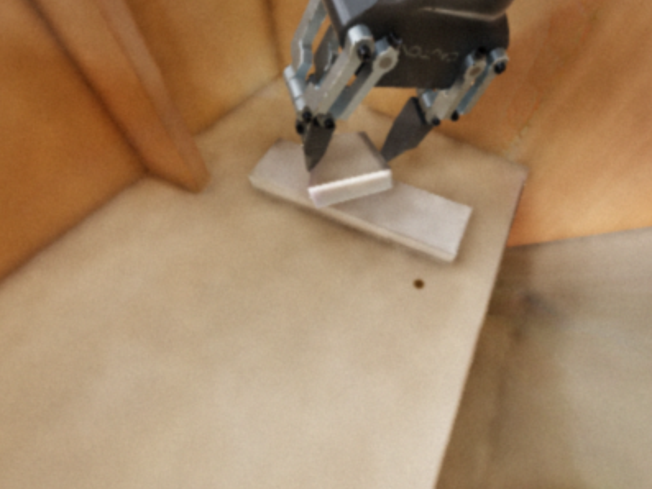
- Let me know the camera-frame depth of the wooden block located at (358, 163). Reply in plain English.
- The photo places the wooden block located at (358, 163) at a depth of 227 millimetres.
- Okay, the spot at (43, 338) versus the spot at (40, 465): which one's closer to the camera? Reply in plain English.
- Measured from the camera, the closer of the spot at (43, 338) and the spot at (40, 465) is the spot at (40, 465).
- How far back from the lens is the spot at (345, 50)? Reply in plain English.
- The camera's distance to the spot at (345, 50) comes out to 127 millimetres.
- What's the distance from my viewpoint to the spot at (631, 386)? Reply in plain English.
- The spot at (631, 386) appears at a camera distance of 176 millimetres.
